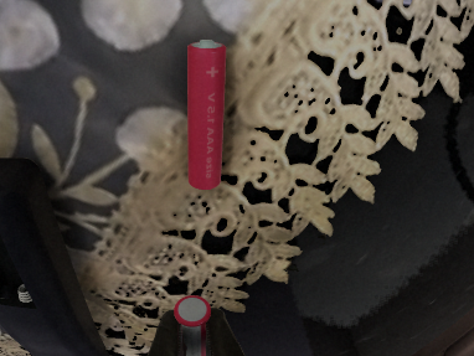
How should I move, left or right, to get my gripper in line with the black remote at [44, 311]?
left
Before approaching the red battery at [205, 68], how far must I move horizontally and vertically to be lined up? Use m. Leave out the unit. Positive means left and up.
-0.005, +0.070
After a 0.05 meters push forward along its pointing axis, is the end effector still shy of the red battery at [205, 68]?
No
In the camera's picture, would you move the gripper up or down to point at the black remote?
down
